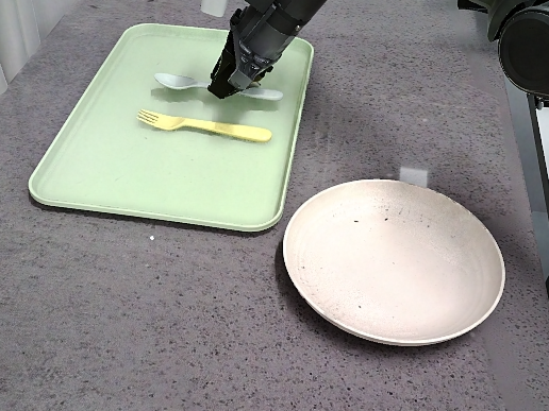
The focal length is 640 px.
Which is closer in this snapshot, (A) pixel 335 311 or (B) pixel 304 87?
(A) pixel 335 311

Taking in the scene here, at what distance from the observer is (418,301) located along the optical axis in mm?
564

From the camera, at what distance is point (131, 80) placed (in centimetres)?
81.3

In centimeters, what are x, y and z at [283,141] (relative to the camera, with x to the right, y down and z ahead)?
(1.0, -7.3, 73.1)

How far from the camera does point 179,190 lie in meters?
0.664

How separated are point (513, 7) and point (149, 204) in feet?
1.239

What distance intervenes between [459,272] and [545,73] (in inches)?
8.20

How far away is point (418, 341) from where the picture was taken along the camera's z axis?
19.81 inches

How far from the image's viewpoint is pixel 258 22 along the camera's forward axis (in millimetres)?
669

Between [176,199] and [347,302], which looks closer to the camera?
[347,302]

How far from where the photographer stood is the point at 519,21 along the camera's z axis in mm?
450

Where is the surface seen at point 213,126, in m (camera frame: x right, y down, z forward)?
(-0.070, -0.090, 0.728)

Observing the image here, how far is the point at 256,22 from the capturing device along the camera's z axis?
0.672 metres

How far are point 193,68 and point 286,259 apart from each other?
378 millimetres

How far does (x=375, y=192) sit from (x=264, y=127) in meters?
0.172

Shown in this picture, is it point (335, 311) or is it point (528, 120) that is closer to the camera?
point (335, 311)

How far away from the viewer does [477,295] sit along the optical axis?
0.566m
